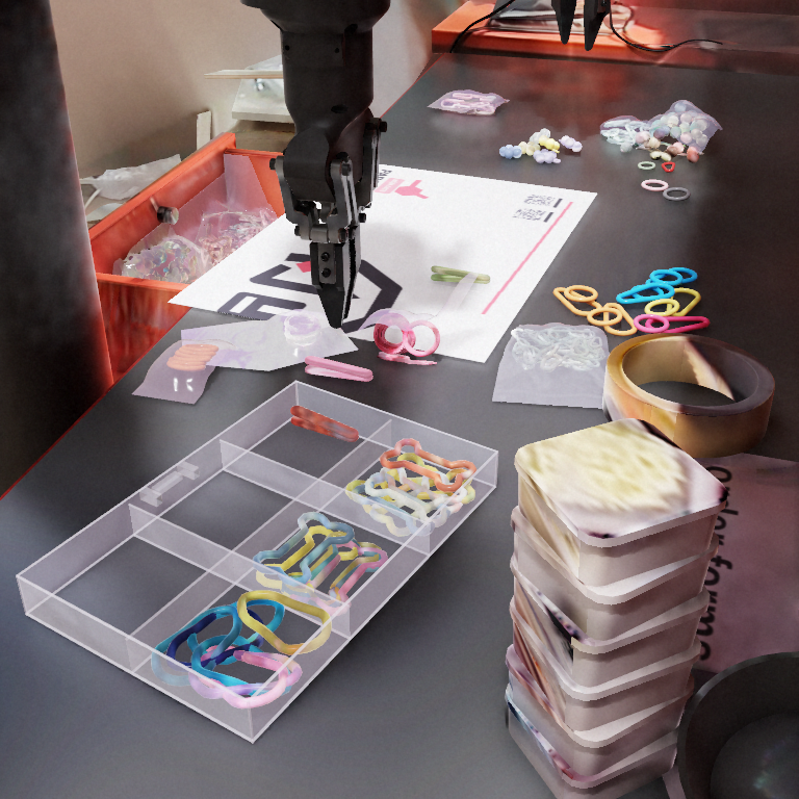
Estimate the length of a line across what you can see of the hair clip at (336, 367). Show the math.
Physical span ~ 4.1 cm
Opposite edges: (309, 364), (372, 373)
Apparent span = sqrt((372 - 309)**2 + (373 - 364)**2) = 64 px
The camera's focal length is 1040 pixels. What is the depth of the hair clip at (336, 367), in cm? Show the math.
Distance = focal length * physical span / apparent span = 1040 * 4.1 / 64 = 66.6 cm
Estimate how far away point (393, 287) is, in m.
0.768
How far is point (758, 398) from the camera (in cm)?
58.3
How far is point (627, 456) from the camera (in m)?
0.351
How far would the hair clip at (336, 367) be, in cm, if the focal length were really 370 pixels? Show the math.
Distance = focal length * physical span / apparent span = 370 * 4.1 / 64 = 23.7 cm
